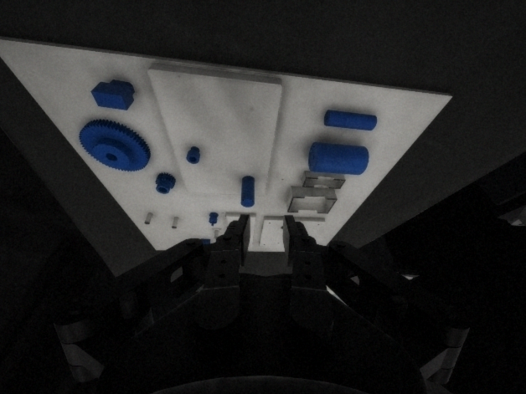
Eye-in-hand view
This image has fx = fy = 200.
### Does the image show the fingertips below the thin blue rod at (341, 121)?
Yes

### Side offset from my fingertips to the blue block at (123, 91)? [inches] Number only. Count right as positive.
-4.4

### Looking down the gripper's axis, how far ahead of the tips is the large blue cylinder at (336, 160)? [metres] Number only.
0.077

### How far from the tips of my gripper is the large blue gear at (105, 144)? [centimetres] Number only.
18.3

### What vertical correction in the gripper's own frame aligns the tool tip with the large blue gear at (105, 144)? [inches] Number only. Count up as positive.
2.4

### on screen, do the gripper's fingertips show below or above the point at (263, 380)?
Above

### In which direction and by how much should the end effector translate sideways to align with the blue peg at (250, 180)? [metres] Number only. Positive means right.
-0.021

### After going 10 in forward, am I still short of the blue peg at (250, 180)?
No

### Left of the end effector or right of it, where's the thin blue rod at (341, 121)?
right

